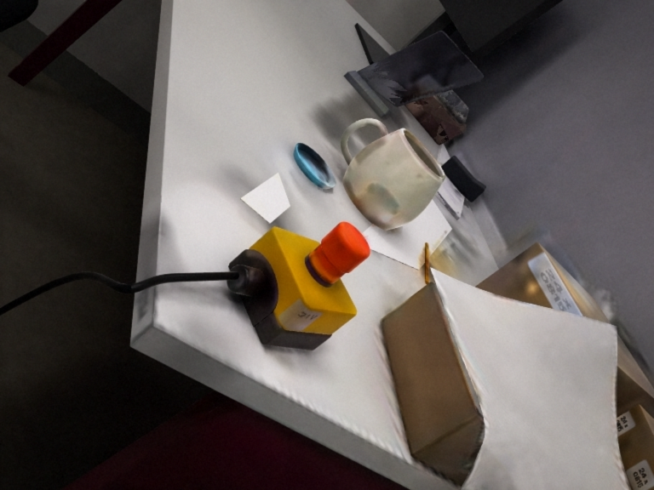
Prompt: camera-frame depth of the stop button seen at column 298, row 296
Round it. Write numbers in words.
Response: sixty centimetres

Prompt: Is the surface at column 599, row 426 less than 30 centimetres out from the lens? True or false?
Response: false

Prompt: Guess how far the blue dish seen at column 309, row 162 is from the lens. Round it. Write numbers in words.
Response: ninety-six centimetres

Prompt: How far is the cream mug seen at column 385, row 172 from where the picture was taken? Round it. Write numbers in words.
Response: ninety-six centimetres

